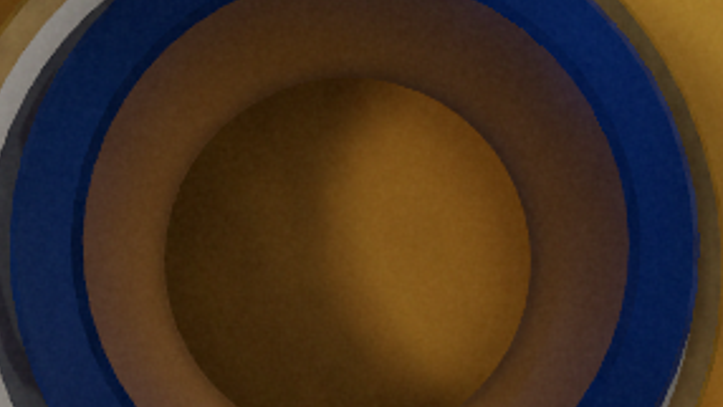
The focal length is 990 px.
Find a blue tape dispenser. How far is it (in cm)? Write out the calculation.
Pixel: (554, 64)
Edges: (10, 246), (699, 246)
Size in the image = 699 - 10 = 689 px
Physical size: about 7.3 cm
Distance = focal length * physical size / size in the image = 990 * 7.3 / 689 = 10.5 cm
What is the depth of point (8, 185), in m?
0.114
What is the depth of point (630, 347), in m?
0.104
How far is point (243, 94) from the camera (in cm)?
14.9
